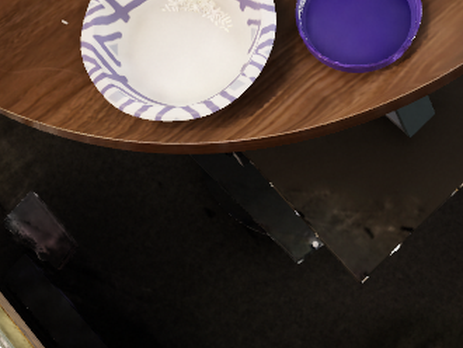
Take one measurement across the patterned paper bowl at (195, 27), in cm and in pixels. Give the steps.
True size ~ 14.6 cm
Edges: (81, 30), (274, 30)
Size in the image = 274 - 81 = 193 px
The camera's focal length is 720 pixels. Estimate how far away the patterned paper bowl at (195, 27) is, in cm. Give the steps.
Depth = focal length * true size / size in the image = 720 * 14.6 / 193 = 54.5 cm
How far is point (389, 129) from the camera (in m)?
0.972
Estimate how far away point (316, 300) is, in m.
1.550
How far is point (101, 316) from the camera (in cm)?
159.3
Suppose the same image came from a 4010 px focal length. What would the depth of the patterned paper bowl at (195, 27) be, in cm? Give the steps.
Depth = focal length * true size / size in the image = 4010 * 14.6 / 193 = 303.3 cm
